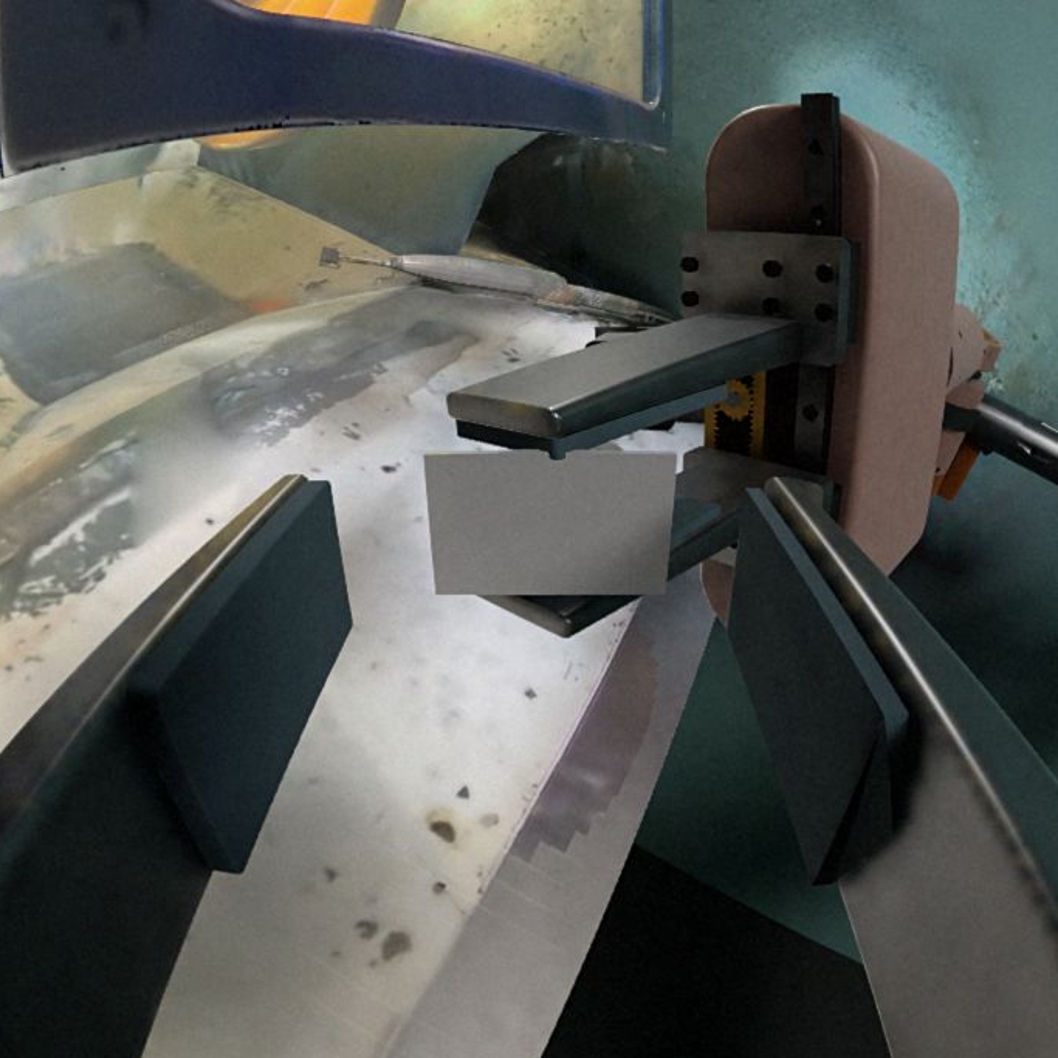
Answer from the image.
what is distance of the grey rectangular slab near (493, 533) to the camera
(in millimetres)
88
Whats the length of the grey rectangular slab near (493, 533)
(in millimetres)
33
